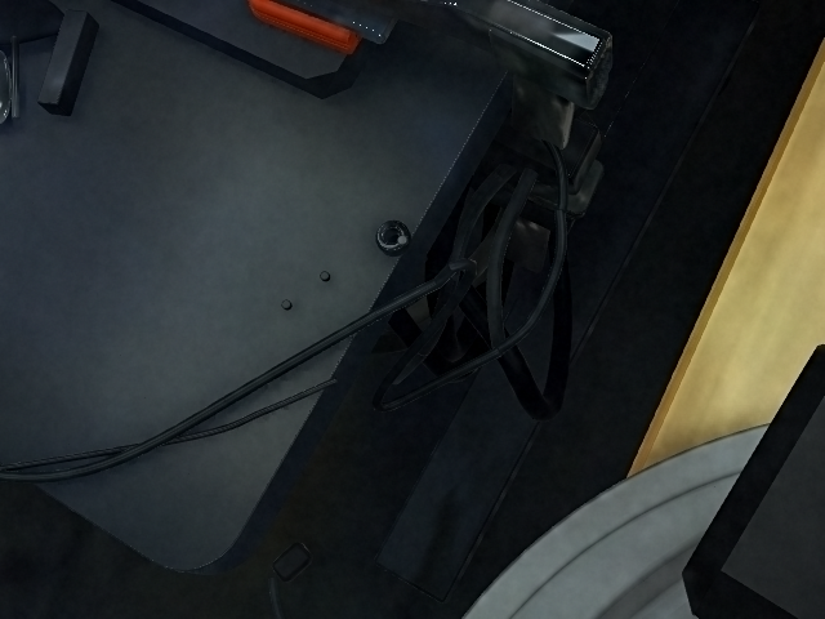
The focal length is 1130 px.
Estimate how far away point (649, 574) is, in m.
0.31
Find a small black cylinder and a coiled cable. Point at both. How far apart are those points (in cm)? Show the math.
Small black cylinder: at (393, 228), depth ≈ 32.0 cm
Coiled cable: at (524, 395), depth ≈ 39.3 cm
Difference across the image ≈ 6.9 cm
Depth difference = 39.3 - 32.0 = 7.3 cm
Straight-line distance = √(difference across the image² + depth difference²) = √(6.9² + 7.3²) = 10.0 cm
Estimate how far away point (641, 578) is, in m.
0.31
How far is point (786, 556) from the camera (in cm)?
19.8
